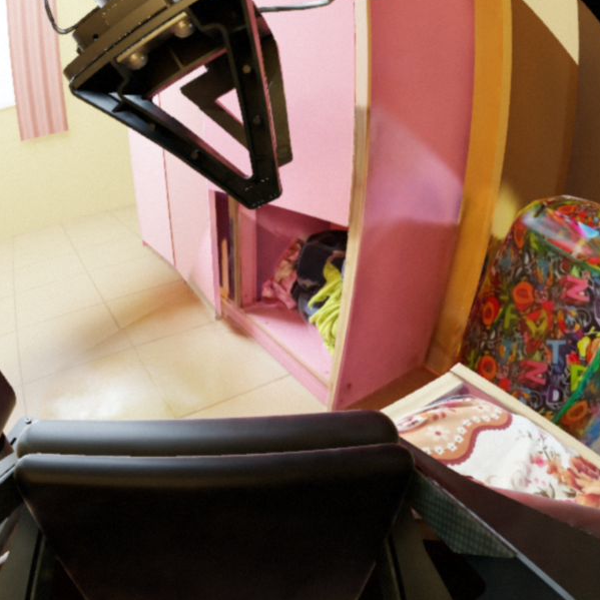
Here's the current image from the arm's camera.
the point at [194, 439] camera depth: 77 millimetres
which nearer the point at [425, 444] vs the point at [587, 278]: the point at [425, 444]
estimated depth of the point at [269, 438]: 79 millimetres
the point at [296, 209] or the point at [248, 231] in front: the point at [296, 209]
